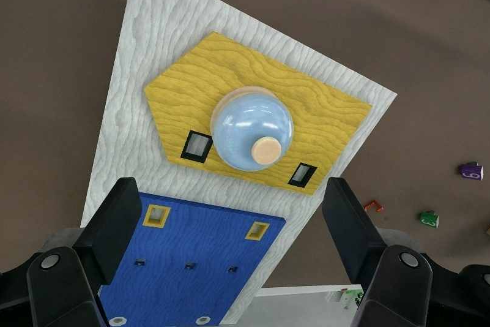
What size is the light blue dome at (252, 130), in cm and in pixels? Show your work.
Actual size ≈ 6.3 cm
Opposite edges: (232, 90), (270, 166)
Apparent size = sqrt((270 - 232)^2 + (166 - 90)^2) = 85 px
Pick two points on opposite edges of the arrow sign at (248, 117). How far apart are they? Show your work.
Actual size ≈ 10.3 cm
Opposite edges: (222, 174), (275, 60)
Apparent size = sqrt((275 - 222)^2 + (174 - 60)^2) = 126 px
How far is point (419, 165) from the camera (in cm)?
40.0
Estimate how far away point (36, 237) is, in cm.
31.1
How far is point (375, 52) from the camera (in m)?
0.29
